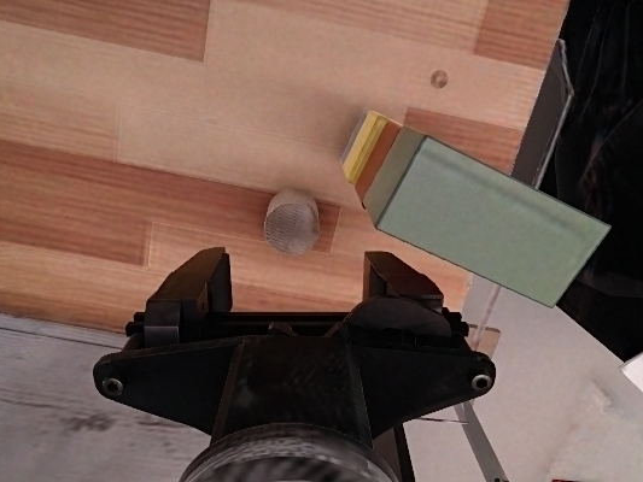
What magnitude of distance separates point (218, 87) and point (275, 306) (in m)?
0.130

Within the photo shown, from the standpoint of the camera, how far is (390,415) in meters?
0.124

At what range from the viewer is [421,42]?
0.236m

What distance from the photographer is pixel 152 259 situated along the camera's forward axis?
271 mm

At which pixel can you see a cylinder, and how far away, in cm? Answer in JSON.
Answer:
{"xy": [281, 218], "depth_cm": 23.4}

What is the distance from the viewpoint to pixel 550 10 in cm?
23.4

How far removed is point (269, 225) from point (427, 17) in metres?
0.129

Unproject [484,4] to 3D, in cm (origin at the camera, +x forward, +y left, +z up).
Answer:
(23.2, -8.0, 11.6)

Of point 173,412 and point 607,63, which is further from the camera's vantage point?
point 607,63

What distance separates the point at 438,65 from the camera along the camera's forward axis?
240 mm

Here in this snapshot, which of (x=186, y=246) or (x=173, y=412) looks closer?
(x=173, y=412)

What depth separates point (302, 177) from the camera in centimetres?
25.7

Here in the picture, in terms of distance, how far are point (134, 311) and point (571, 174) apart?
1.211ft

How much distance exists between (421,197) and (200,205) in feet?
0.538

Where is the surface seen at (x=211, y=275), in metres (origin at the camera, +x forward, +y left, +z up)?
(0.145, 0.034, -0.011)

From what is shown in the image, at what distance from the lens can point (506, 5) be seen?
0.762 feet

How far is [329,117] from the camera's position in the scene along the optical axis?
0.810ft
